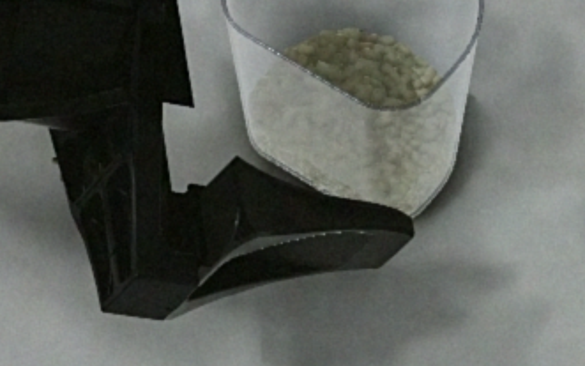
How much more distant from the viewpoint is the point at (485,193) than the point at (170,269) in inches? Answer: ~4.7in
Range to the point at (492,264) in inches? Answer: ~29.8in
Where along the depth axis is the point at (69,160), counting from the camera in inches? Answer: ~27.2in
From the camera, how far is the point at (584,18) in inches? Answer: ~31.5in
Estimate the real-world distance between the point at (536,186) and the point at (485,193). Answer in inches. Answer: ~0.6in
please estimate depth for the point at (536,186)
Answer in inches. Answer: ~30.3in
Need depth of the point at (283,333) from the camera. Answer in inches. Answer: ~29.4in
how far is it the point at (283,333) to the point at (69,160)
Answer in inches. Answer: ~3.7in
